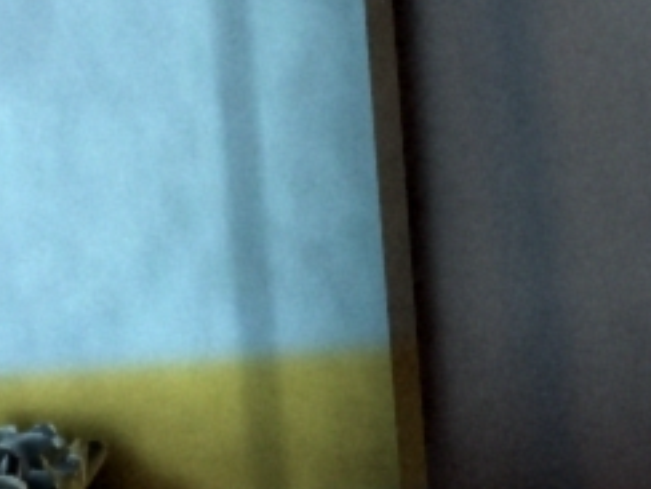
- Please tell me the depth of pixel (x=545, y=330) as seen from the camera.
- 10 cm
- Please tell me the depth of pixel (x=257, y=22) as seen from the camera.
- 10 cm
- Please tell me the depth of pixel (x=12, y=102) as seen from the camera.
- 10 cm
